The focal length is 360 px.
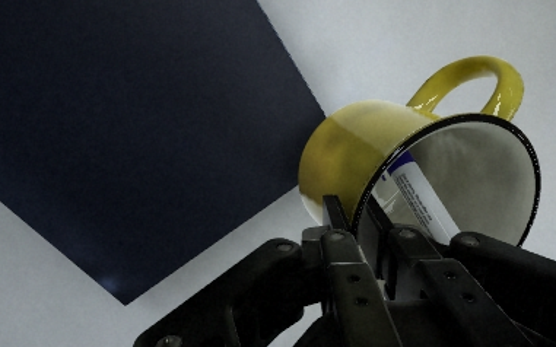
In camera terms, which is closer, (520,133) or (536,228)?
(520,133)

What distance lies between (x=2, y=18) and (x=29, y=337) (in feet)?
0.865

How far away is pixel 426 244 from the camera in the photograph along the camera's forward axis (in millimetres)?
114

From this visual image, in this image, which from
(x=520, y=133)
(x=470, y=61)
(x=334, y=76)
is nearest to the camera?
(x=520, y=133)

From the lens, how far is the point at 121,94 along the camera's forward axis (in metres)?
0.225

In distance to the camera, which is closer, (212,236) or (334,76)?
(212,236)

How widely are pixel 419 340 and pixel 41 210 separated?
0.246 metres

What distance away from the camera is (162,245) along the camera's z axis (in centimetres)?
26.2

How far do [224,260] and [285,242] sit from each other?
8.76 inches

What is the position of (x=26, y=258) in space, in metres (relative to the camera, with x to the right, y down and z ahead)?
(-0.203, 0.069, 0.289)

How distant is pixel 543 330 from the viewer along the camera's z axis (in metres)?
0.103

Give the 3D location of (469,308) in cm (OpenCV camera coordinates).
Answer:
(4.3, 3.0, 7.9)

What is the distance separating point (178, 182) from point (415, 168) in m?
0.154

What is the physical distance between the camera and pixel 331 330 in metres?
0.083

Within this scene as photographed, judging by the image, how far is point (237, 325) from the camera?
10.4cm

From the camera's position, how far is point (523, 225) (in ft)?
0.560

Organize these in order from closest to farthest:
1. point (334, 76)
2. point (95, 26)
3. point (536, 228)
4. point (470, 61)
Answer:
point (470, 61), point (95, 26), point (334, 76), point (536, 228)

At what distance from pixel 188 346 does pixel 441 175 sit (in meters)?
0.190

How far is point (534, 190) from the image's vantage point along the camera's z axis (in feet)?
0.539

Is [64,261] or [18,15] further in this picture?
[64,261]

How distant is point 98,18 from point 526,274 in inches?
9.27

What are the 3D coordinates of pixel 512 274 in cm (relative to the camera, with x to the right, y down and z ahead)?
(6.8, 2.9, 10.2)

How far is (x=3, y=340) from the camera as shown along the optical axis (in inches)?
12.07
